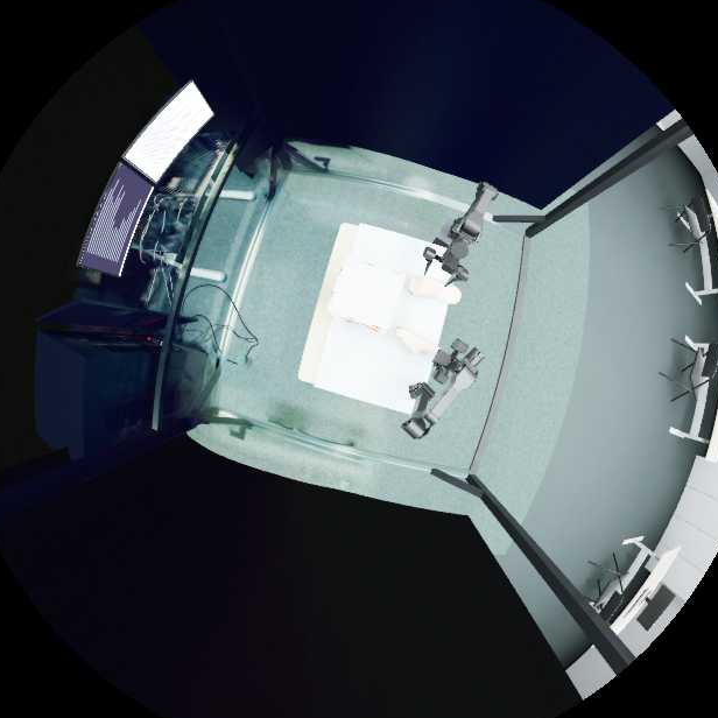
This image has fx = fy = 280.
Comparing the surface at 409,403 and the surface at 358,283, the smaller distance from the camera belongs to the surface at 358,283.
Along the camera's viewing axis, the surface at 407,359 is 1.27 m out.
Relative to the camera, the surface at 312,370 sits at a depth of 1.29 m.
